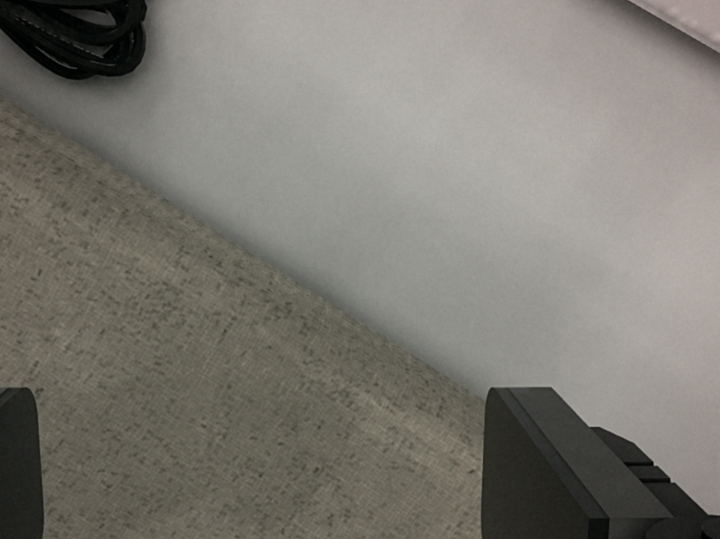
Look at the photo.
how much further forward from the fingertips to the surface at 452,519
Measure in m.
0.098 metres

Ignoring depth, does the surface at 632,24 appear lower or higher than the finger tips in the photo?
Higher

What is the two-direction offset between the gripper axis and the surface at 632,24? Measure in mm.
Right by 93 millimetres, up by 68 millimetres

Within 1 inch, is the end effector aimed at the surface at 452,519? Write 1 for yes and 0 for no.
0

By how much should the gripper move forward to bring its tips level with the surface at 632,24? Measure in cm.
14.8 centimetres

